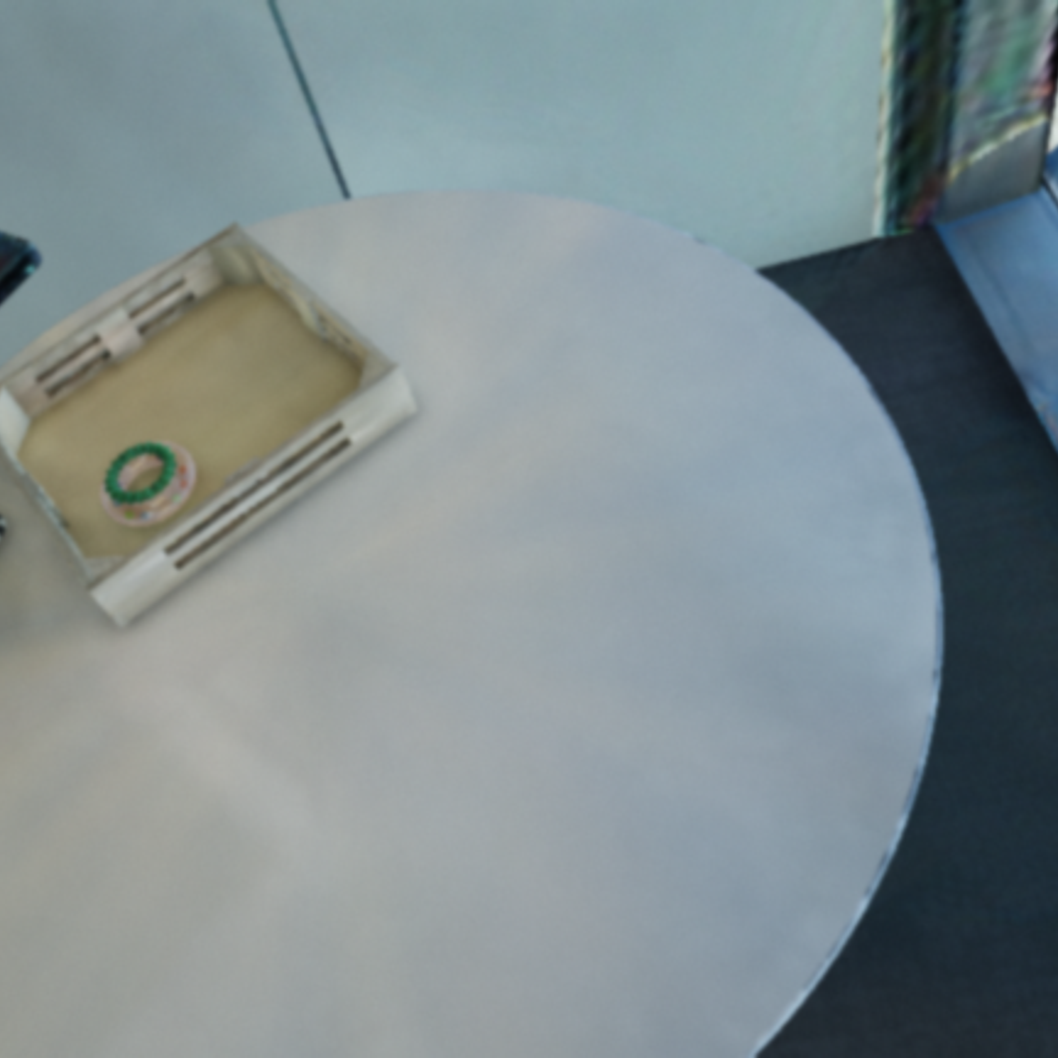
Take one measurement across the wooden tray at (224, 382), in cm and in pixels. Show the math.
Actual size ≈ 30.1 cm
Edge pixels: (39, 519), (330, 305)
Apparent size = sqrt((330 - 39)^2 + (519 - 305)^2) = 361 px
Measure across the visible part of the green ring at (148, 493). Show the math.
Actual size ≈ 6.4 cm
Edge pixels: (105, 490), (175, 455)
Apparent size = sqrt((175 - 105)^2 + (490 - 455)^2) = 78 px
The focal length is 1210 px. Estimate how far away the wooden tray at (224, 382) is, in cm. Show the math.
Depth = focal length * actual size / apparent size = 1210 * 30.1 / 361 = 100.9 cm
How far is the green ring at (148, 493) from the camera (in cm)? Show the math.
Depth = focal length * actual size / apparent size = 1210 * 6.4 / 78 = 99.3 cm
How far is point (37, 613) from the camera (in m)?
0.993
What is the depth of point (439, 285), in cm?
109.7
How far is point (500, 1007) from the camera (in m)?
0.719
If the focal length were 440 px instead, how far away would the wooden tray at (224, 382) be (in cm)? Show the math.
Depth = focal length * actual size / apparent size = 440 * 30.1 / 361 = 36.7 cm
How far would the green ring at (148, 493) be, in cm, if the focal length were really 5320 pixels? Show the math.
Depth = focal length * actual size / apparent size = 5320 * 6.4 / 78 = 436.5 cm
